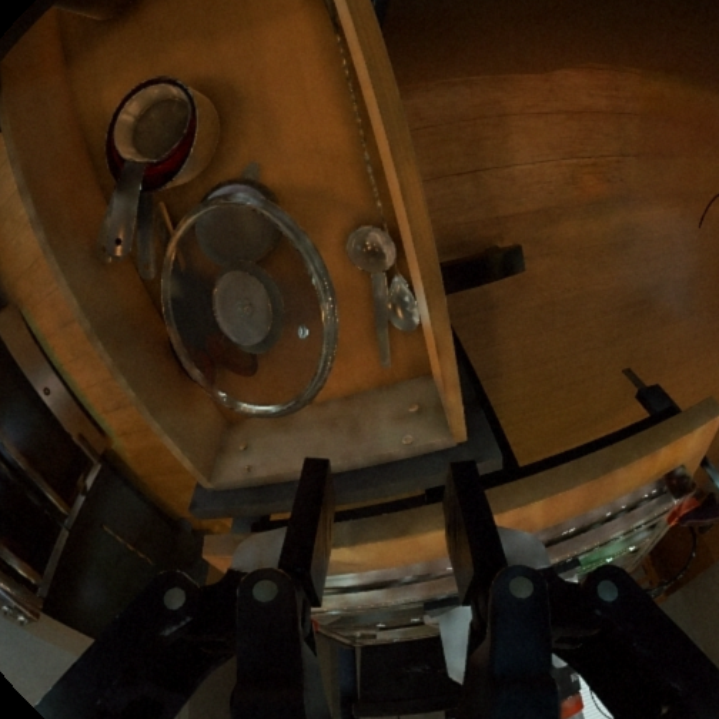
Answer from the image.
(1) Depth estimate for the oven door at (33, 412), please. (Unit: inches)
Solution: 33 inches
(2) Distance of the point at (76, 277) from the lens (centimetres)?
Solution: 20 centimetres
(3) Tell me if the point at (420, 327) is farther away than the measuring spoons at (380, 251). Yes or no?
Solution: yes
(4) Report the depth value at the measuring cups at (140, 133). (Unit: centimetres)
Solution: 18 centimetres
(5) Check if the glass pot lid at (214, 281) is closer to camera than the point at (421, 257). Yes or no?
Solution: no
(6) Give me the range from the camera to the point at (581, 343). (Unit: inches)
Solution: 41 inches
